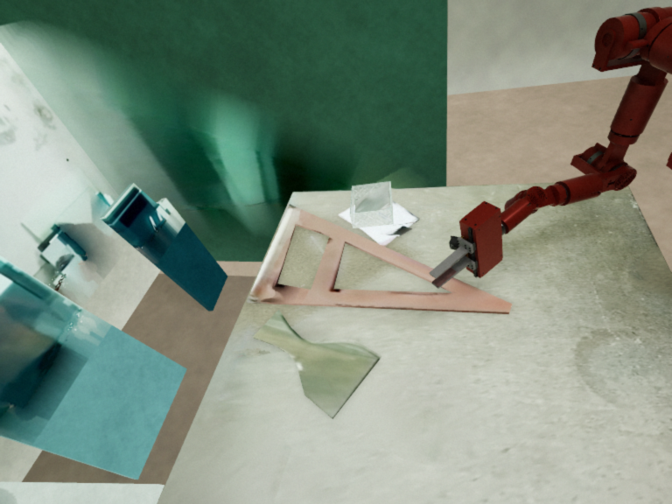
Q: How far does the clear textured glass box at 374,221 lie from the point of view of this shot? Report lengths in cm. Format: JSON
A: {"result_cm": 120.0}
Q: Need depth of the surface at 394,259 from the camera. Report lengths in cm. Format: JSON
A: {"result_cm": 109.5}
Q: Verify: the surface at 367,347 has smaller depth from the camera than the surface at 320,271. Format: JSON
A: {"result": true}
Q: how far between the surface at 320,271 and the clear textured glass box at 374,221
Report lengths in cm. Format: JSON
A: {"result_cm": 24.3}
Q: farther from camera: the surface at 492,302 or the surface at 406,218? Format: JSON
A: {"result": "surface at 406,218"}
Q: How much distance separates the camera from the surface at 395,215? Report lengths in cm. Format: JSON
A: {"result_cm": 122.9}
